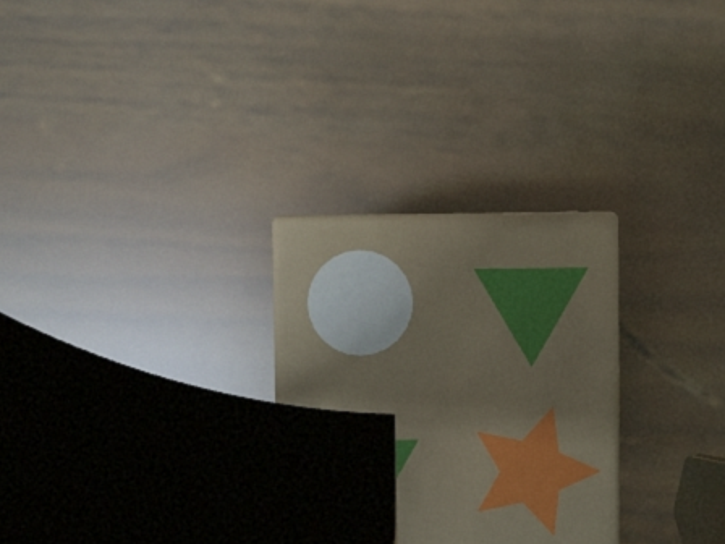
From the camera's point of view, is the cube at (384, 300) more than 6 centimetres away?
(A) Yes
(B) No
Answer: A
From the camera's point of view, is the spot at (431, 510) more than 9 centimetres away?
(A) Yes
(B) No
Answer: A
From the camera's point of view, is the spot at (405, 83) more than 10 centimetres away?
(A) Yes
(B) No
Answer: A
